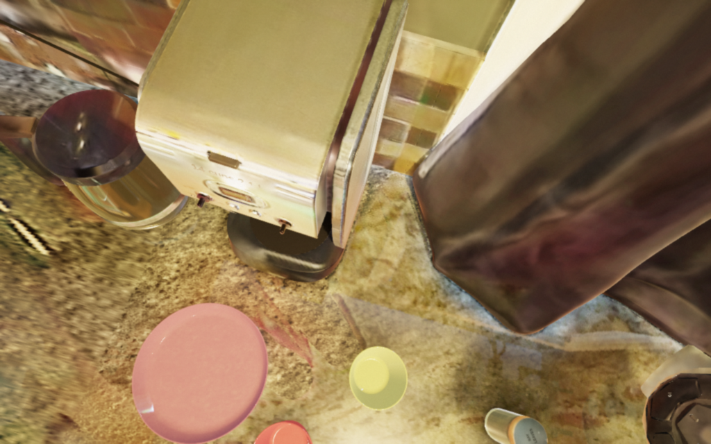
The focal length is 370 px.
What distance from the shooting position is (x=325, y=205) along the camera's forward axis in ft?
1.24

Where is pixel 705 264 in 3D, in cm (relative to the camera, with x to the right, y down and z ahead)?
(50.9, 6.2, 53.4)

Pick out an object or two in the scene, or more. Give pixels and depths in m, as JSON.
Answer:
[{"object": "yellow cup", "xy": [380, 388], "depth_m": 0.545}, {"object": "dark round lid", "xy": [98, 141], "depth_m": 0.449}, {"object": "pink plate", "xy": [228, 356], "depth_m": 0.546}, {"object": "spice jar", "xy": [500, 430], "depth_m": 0.492}]

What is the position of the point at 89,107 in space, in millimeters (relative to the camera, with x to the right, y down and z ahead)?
(-336, -145, 464)

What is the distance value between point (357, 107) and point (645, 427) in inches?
11.87

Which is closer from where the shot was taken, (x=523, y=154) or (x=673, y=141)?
(x=673, y=141)

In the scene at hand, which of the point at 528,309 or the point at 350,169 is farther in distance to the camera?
the point at 528,309

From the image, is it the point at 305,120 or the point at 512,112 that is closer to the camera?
the point at 305,120

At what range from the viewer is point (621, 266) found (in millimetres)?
472

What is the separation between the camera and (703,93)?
11.35 inches

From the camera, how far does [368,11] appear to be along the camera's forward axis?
1.035ft

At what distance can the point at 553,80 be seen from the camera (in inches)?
14.57

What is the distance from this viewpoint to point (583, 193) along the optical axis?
39.7cm

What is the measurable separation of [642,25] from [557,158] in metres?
0.15

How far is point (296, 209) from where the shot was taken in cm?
32.7

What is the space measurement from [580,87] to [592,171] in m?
0.09

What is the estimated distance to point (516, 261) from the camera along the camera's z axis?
0.54 metres

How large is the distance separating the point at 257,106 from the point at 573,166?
0.35 metres
